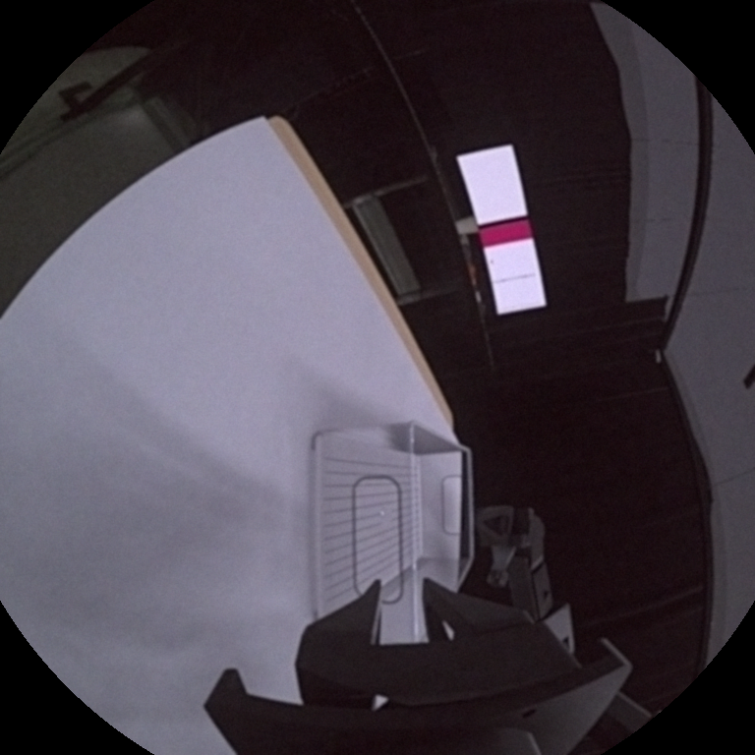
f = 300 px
Prompt: Horizontal alignment with the spot at pixel (x=231, y=145) requires moving which way, left or right?
Response: left

Prompt: Where does the spot at pixel (x=291, y=452) sit laterally compared with the fingertips?
Response: left: 70mm

Prompt: Which direction along the image's vertical axis must the gripper shift to point at the spot at pixel (x=285, y=401)?
Response: up

Prompt: In the direction the gripper is pointing, how far off is the spot at pixel (x=291, y=452)?
Response: approx. 60mm

Prompt: What's the lateral misalignment of the spot at pixel (x=285, y=401) relative to the jaws?
Response: left: 74mm

Prompt: Along the approach axis only, how far from the fingertips to the spot at pixel (x=231, y=145)?
Response: approx. 13mm

